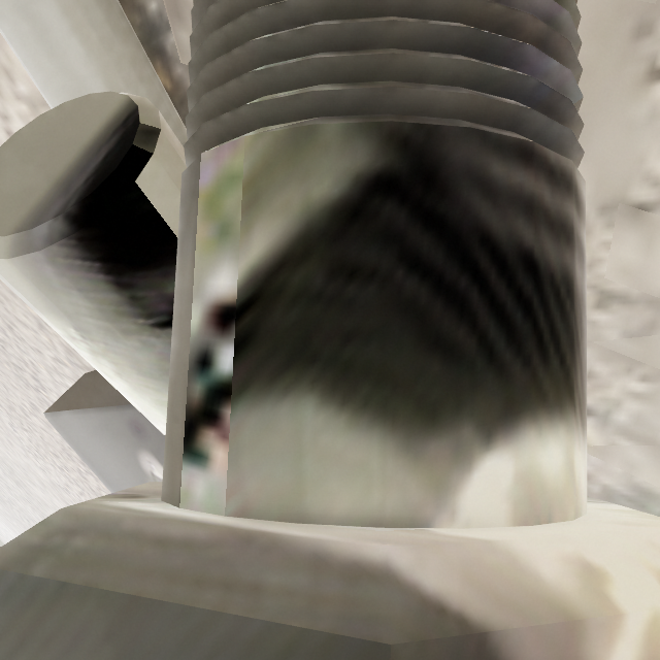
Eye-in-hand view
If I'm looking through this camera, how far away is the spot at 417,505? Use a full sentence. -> The estimated depth of the spot at 417,505 from the camera is 6.4 centimetres.
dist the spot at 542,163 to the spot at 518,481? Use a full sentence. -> Measured in 3D, the distance from the spot at 542,163 to the spot at 518,481 is 3.0 centimetres.
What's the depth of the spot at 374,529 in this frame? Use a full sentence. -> The distance from the camera to the spot at 374,529 is 6.2 centimetres.
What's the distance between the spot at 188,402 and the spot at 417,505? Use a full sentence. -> The segment joining the spot at 188,402 and the spot at 417,505 has a length of 2.5 centimetres.
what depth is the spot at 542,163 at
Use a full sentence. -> Relative to the camera, the spot at 542,163 sits at a depth of 7.3 centimetres.
